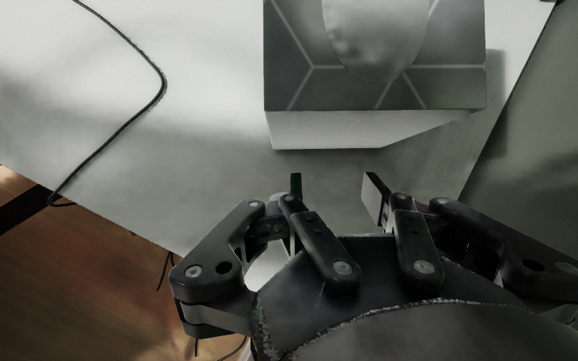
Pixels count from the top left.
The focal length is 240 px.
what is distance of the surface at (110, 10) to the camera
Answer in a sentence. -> The surface at (110, 10) lies at roughly 24.5 cm from the camera.
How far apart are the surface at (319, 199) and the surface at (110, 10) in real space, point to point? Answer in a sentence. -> Measured in 3D, the distance from the surface at (319, 199) to the surface at (110, 10) is 29.3 cm.
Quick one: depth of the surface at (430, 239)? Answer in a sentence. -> The image puts the surface at (430, 239) at a depth of 8.5 cm.
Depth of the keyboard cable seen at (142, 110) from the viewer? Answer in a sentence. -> The scene depth at the keyboard cable seen at (142, 110) is 24.1 cm.
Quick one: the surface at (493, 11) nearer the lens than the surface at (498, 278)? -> no
